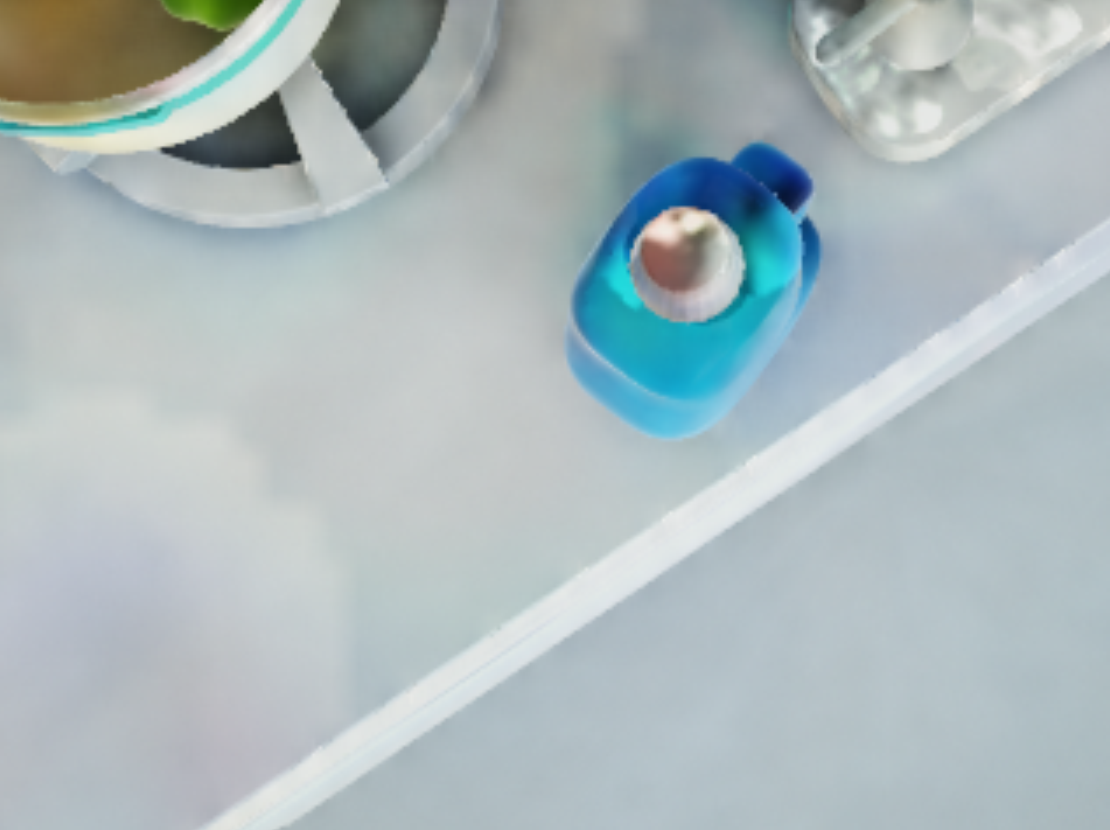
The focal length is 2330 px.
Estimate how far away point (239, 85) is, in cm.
55.9
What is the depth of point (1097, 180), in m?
0.624
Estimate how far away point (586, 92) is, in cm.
62.2
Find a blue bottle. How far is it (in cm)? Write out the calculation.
Pixel: (726, 351)
Opposite edges: (609, 412), (783, 151)
Size in pixels = sqrt((783 - 609)^2 + (412 - 151)^2) = 314 px
Actual size ≈ 7.5 cm
Distance from the camera = focal length * actual size / size in pixels = 2330 * 7.5 / 314 = 55.7 cm
